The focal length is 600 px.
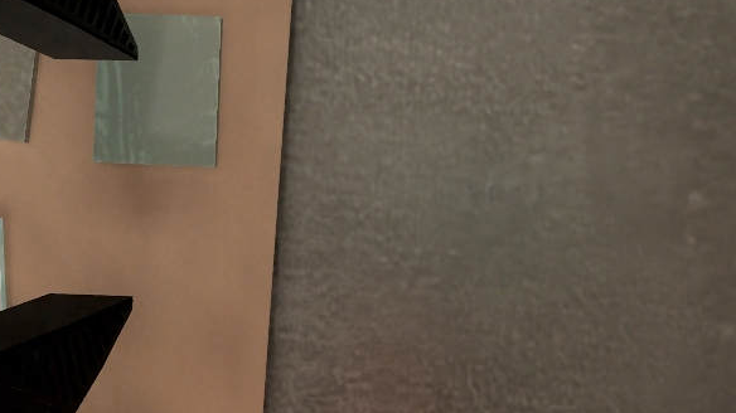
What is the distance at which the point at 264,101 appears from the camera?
8.38 inches

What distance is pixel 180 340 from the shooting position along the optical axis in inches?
8.48

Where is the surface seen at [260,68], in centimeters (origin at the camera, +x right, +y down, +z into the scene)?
(-3.9, -5.0, 21.3)

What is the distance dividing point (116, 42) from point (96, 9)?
0.013m

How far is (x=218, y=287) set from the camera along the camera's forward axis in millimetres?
215

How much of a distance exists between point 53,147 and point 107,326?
3.17 inches

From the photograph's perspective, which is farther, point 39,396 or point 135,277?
point 135,277

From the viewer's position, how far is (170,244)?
21.4 cm

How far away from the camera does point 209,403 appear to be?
216 mm

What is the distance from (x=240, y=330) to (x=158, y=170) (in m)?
0.065

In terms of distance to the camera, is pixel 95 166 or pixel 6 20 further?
pixel 95 166

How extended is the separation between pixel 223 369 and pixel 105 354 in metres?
0.054

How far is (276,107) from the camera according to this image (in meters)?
0.213

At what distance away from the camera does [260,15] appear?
0.696 feet

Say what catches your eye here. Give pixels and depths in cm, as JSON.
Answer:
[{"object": "glass pane", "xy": [145, 97], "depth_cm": 21.0}]

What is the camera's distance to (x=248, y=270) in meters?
0.215

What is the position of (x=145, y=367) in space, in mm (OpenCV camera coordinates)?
(-81, 58, 216)
